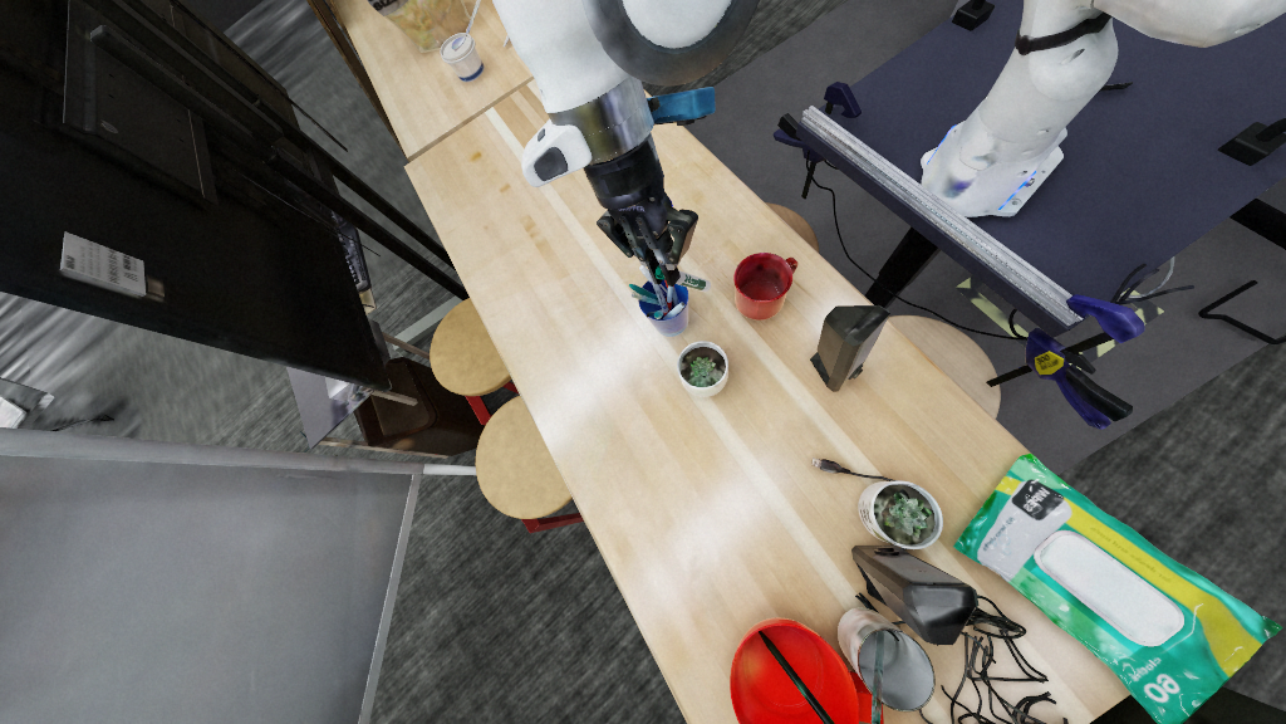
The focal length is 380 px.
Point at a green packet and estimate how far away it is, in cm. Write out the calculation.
Position in the image: (1042, 527)
Opposite edges: (1078, 640), (1149, 543)
Size in the image = √((1149 − 1078)² + (640 − 543)²) = 120 px
Real size ≈ 13.8 cm
Distance from the camera = focal length × real size ÷ size in the image = 380 × 13.8 ÷ 120 = 43.7 cm
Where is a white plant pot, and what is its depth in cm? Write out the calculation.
Position in the image: (703, 370)
Opposite edges: (702, 340), (702, 396)
Size in the image = 396 − 340 = 56 px
Real size ≈ 9.0 cm
Distance from the camera = focal length × real size ÷ size in the image = 380 × 9.0 ÷ 56 = 61.1 cm
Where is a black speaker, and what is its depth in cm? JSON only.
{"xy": [908, 581], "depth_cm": 37.2}
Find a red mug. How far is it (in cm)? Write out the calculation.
Position in the image: (759, 294)
Opposite edges: (749, 318), (771, 254)
Size in the image = √((771 − 749)² + (318 − 254)²) = 68 px
Real size ≈ 10.8 cm
Distance from the camera = focal length × real size ÷ size in the image = 380 × 10.8 ÷ 68 = 60.4 cm
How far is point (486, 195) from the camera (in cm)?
88.5
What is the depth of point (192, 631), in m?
0.859
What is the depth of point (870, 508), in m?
0.487
